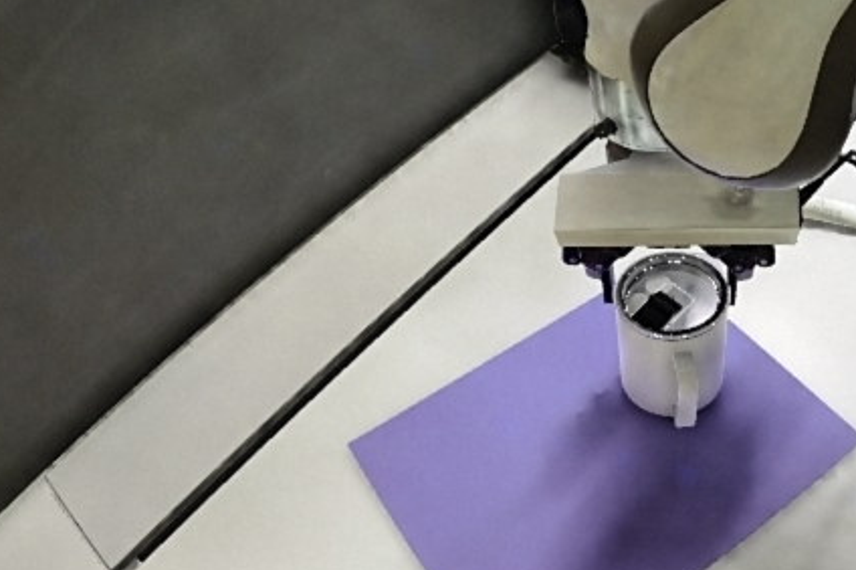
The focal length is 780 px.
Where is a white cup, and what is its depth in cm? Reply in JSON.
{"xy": [659, 362], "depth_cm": 56.0}
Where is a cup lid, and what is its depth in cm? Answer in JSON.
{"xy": [663, 283], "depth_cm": 58.0}
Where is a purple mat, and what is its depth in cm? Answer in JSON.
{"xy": [568, 532], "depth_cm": 55.5}
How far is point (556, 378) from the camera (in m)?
0.653
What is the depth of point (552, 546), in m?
0.549
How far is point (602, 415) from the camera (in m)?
0.622
